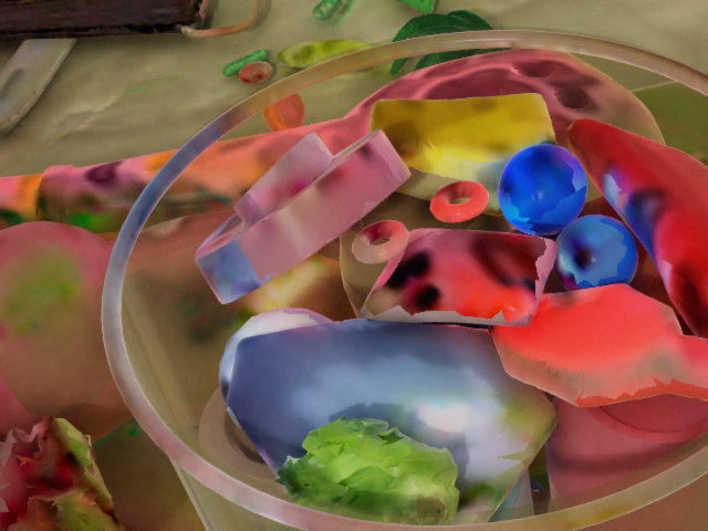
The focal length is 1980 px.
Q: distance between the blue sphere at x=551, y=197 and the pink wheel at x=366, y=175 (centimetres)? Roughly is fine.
4
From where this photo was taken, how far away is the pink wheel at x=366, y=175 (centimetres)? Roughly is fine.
42
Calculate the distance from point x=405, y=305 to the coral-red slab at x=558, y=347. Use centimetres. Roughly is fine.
3
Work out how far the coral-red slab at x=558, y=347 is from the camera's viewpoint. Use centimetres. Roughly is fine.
39
